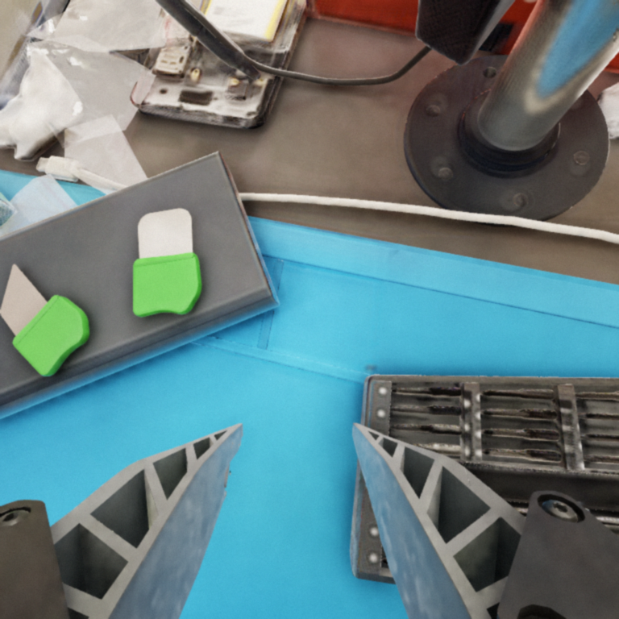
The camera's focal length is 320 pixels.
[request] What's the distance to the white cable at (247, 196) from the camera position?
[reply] around 16.9 centimeters
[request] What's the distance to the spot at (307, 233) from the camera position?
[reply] around 16.1 centimeters
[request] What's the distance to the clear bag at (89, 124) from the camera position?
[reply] around 18.2 centimeters
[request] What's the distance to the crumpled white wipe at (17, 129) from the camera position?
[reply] around 17.7 centimeters
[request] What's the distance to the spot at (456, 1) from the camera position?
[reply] around 9.6 centimeters
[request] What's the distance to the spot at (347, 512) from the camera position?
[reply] around 13.8 centimeters
